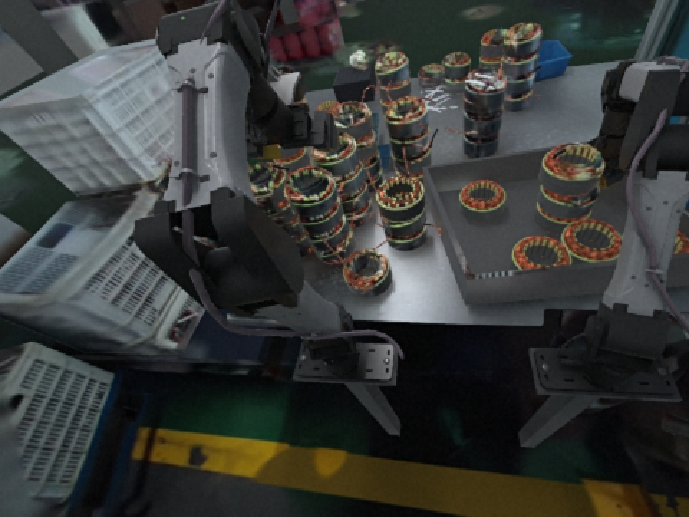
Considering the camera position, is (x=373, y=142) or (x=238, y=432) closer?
(x=373, y=142)

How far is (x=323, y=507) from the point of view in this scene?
3.576 ft

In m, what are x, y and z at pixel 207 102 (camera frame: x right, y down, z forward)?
(-0.117, -0.138, 0.292)

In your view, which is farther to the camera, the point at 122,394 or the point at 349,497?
the point at 122,394

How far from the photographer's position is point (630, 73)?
18.57 inches

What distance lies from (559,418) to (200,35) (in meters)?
0.938

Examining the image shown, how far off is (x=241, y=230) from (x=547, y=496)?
1255mm

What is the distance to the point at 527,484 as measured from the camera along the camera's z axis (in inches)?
37.18

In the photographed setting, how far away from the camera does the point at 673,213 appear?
0.355 meters

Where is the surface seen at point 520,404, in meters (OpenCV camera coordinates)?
(0.665, 0.546, 1.084)

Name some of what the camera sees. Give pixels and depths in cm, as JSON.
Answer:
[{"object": "stator", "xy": [356, 127], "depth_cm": 79.5}]

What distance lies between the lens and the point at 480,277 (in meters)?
0.571

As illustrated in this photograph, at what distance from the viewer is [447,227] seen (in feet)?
2.203

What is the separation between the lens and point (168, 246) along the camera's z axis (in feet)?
0.856

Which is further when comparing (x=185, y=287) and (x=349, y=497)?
(x=349, y=497)

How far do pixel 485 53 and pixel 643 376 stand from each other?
44.89 inches

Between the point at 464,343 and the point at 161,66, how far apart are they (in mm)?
1672

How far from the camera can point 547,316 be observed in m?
1.243
